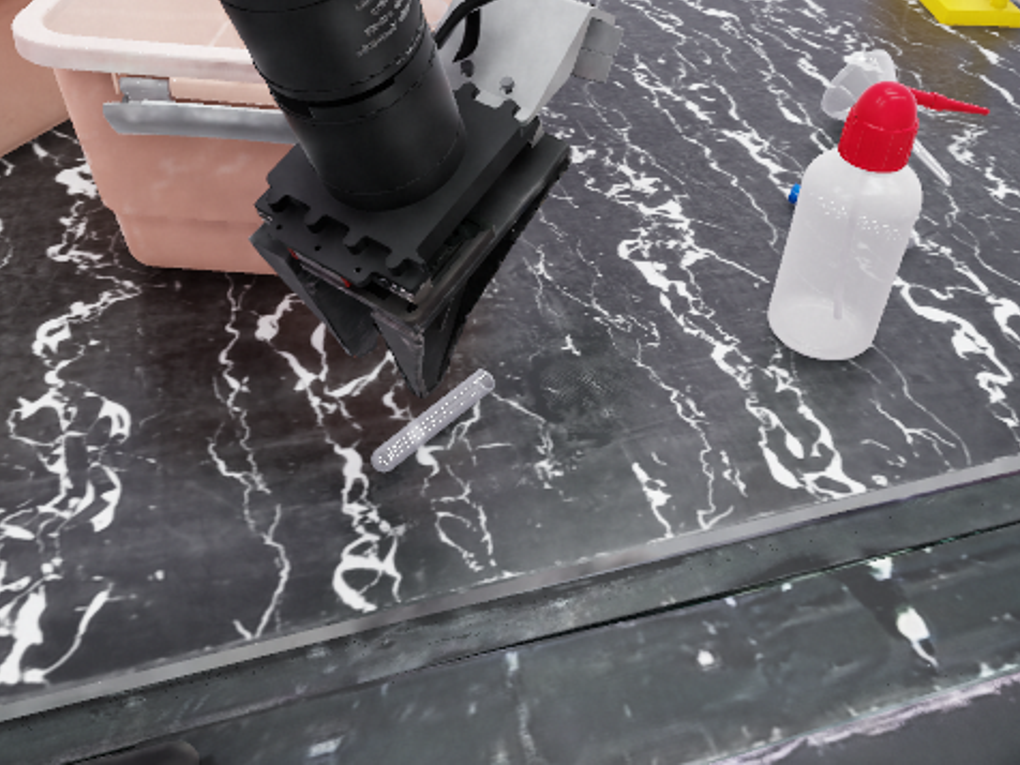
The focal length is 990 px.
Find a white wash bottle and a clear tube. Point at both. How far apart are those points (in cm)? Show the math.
White wash bottle: at (843, 249), depth ≈ 49.2 cm
Clear tube: at (414, 436), depth ≈ 46.0 cm
Difference in the image plane ≈ 22.5 cm
Depth difference = 49.2 - 46.0 = 3.2 cm
Total distance = √(difference in the image plane² + depth difference²) = √(22.5² + 3.2²) = 22.7 cm
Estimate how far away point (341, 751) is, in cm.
35.8
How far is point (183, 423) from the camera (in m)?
0.47
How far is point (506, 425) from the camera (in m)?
0.48
